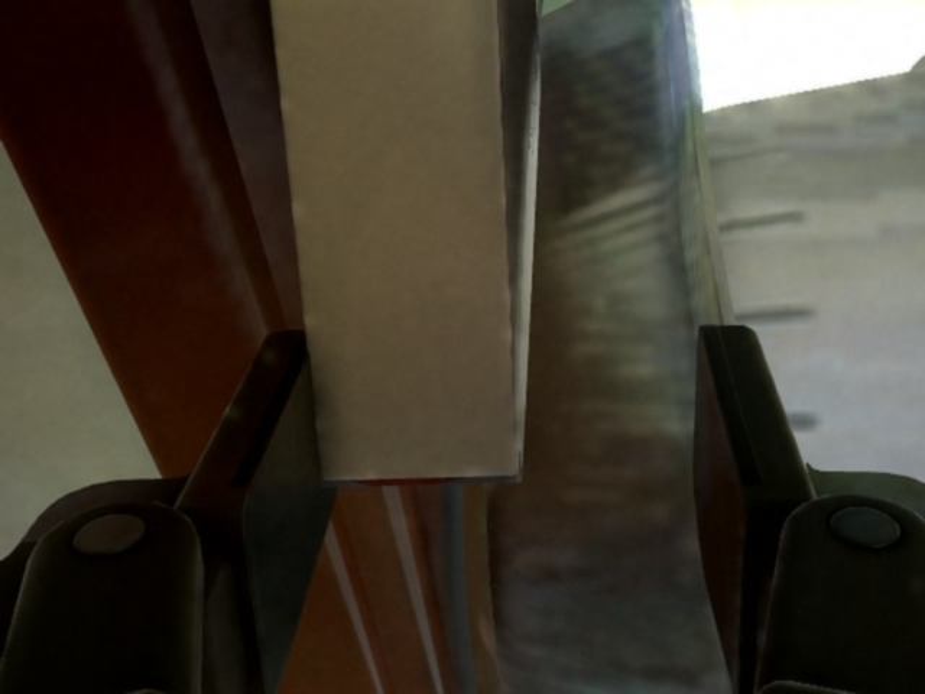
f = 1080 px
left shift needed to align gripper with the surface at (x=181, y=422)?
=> yes
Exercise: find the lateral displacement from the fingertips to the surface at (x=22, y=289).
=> left by 129 millimetres
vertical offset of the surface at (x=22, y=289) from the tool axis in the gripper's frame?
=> down by 43 millimetres
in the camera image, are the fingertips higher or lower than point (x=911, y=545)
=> higher
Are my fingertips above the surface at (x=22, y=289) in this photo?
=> no
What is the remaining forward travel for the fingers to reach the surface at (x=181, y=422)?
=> 46 millimetres
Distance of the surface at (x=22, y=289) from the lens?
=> 270 millimetres
